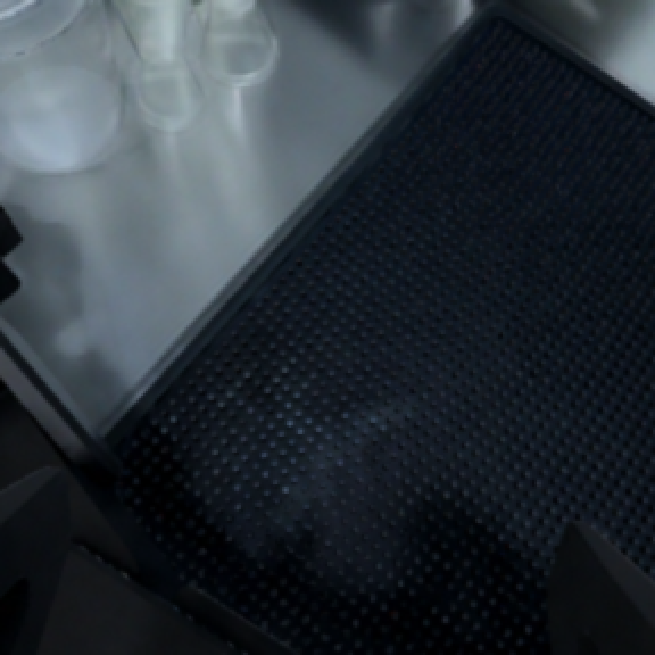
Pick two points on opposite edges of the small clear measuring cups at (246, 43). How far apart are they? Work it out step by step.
Actual size ≈ 4.0 cm
Opposite edges: (202, 43), (277, 43)
Size in pixels = 277 - 202 = 75 px
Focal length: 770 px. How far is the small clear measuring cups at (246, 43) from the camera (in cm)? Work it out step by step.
Distance from the camera = focal length × actual size / size in pixels = 770 × 4.0 / 75 = 41.1 cm
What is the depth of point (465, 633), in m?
0.34
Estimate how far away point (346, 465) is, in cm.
36.6
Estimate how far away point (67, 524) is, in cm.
11.0
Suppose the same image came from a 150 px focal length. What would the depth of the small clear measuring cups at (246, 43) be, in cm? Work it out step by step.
Distance from the camera = focal length × actual size / size in pixels = 150 × 4.0 / 75 = 8.0 cm
